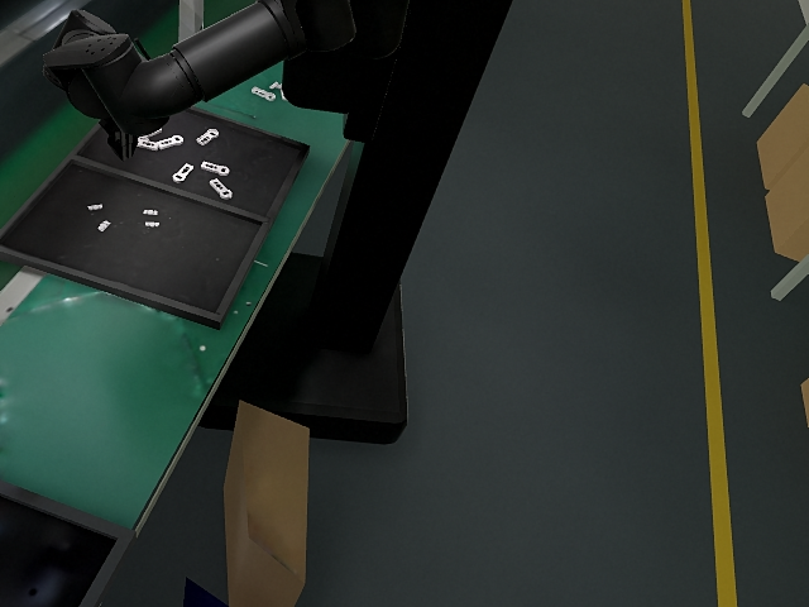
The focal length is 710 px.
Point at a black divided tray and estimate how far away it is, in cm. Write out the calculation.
Location: (183, 244)
Edge pixels: (54, 169), (266, 237)
Apparent span = sqrt((266 - 54)**2 + (237 - 169)**2) = 223 px
Real span ~ 43.1 cm
Distance from the camera = focal length * real span / apparent span = 710 * 43.1 / 223 = 137.2 cm
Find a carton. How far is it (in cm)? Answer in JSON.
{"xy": [255, 476], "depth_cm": 144.0}
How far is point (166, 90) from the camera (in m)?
0.957
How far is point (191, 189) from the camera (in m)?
1.465
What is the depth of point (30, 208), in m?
1.324
